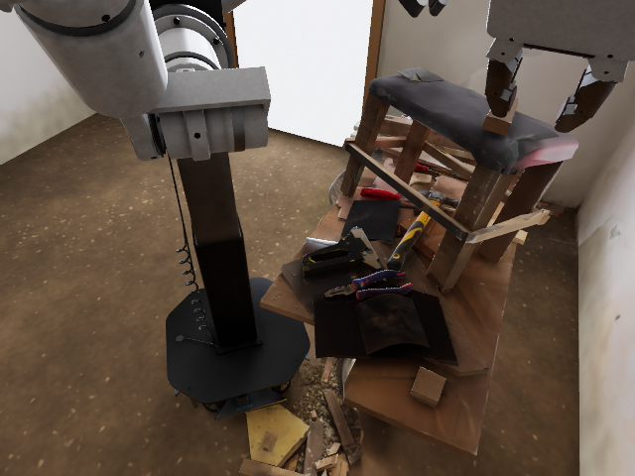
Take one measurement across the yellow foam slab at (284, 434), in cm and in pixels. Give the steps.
Physical span: about 21.6 cm
Edges: (249, 439), (308, 432)
Span in the image = sqrt((308 - 249)^2 + (439 - 432)^2) = 59 px
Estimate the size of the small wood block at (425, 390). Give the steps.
Physical span: about 5.0 cm
Edges: (421, 401), (434, 373)
Span in the image = sqrt((434 - 421)^2 + (401 - 373)^2) = 31 px
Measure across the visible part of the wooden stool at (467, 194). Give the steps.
Physical span: about 44.9 cm
Edges: (345, 139), (534, 224)
Span in the image = sqrt((534 - 345)^2 + (224 - 139)^2) = 207 px
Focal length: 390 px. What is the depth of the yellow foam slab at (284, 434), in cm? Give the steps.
Depth = focal length * physical span / span in the image = 390 * 21.6 / 59 = 142.8 cm
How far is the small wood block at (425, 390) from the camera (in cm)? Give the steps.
Depth = focal length * physical span / span in the image = 390 * 5.0 / 31 = 62.9 cm
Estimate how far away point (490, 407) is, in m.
1.575
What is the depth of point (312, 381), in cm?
164.1
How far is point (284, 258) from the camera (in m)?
2.186
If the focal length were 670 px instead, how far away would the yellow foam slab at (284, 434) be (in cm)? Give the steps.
Depth = focal length * physical span / span in the image = 670 * 21.6 / 59 = 245.3 cm
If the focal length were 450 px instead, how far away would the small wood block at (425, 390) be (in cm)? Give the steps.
Depth = focal length * physical span / span in the image = 450 * 5.0 / 31 = 72.6 cm
